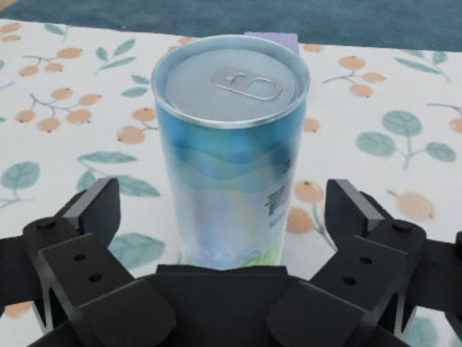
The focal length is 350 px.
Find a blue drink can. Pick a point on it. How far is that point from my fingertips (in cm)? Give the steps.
Where the fingertips would meet: pixel (222, 195), depth: about 15.1 cm
Blue drink can: pixel (216, 194), depth: about 12.4 cm
Ahead = object depth - fingertip depth = 12.4 - 15.1 = -2.7 cm
Right of the fingertips: about -0.2 cm
Down from the fingertips: about -0.5 cm
Straight-line distance = sqrt(ahead^2 + right^2 + down^2) = sqrt((-2.7)^2 + (-0.2)^2 + (-0.5)^2) = 2.8 cm
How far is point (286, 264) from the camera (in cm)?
22.1
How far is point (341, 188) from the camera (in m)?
0.129
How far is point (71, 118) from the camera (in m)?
0.338
